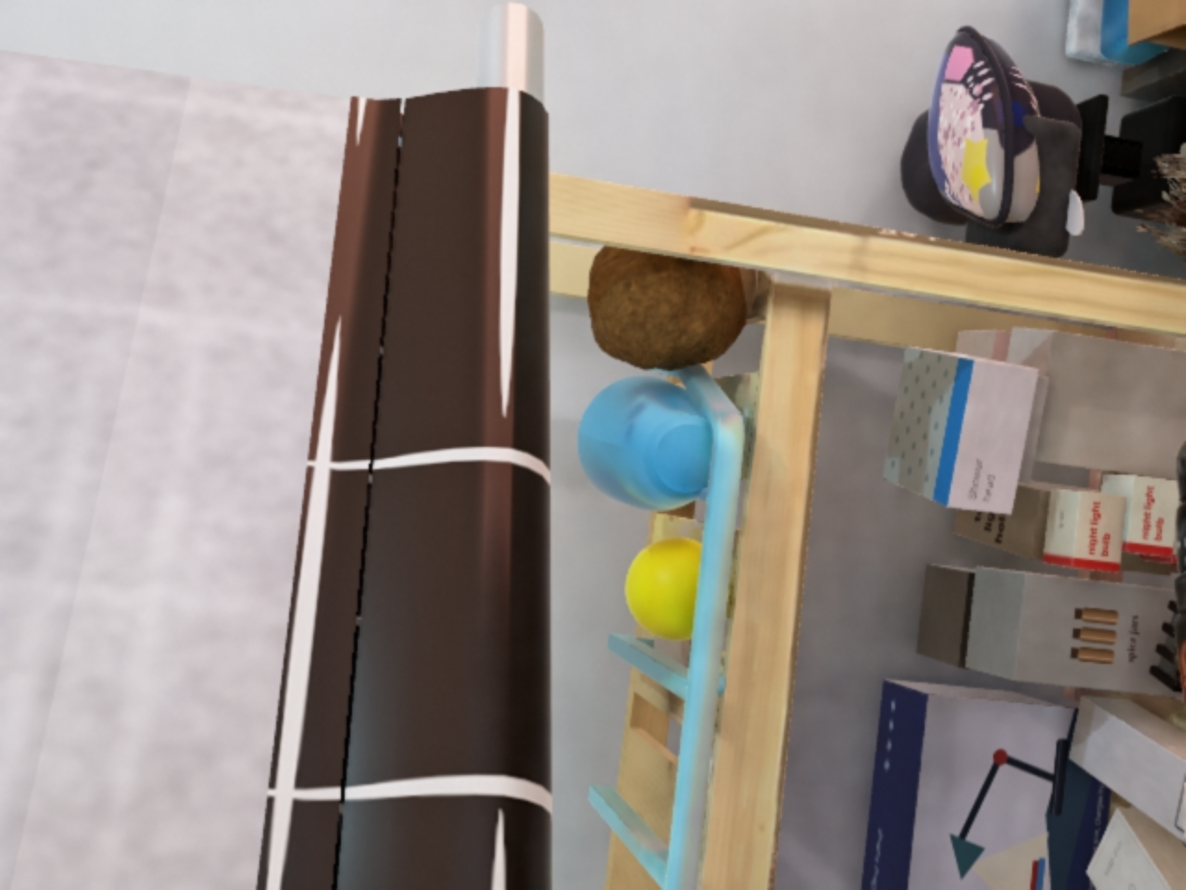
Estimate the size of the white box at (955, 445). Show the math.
Physical size ~ 12.9 cm
Endpoints: (944, 505), (972, 356)
Size in pixels = sqrt((972 - 944)**2 + (505 - 356)**2) = 152 px
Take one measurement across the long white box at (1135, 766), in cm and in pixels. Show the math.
Physical size ~ 8.0 cm
Endpoints: (1116, 793), (1167, 723)
Size in pixels = sqrt((1167 - 1116)**2 + (793 - 723)**2) = 87 px
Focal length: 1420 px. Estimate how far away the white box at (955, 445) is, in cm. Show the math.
Depth = focal length * physical size / size in pixels = 1420 * 12.9 / 152 = 120.5 cm
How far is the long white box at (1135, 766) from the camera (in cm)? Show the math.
Depth = focal length * physical size / size in pixels = 1420 * 8.0 / 87 = 130.6 cm
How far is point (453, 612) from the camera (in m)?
0.17
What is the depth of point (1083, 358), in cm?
125.3
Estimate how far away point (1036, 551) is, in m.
1.30
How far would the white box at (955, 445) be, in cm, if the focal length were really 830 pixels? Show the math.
Depth = focal length * physical size / size in pixels = 830 * 12.9 / 152 = 70.4 cm
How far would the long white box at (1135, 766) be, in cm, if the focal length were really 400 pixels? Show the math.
Depth = focal length * physical size / size in pixels = 400 * 8.0 / 87 = 36.8 cm
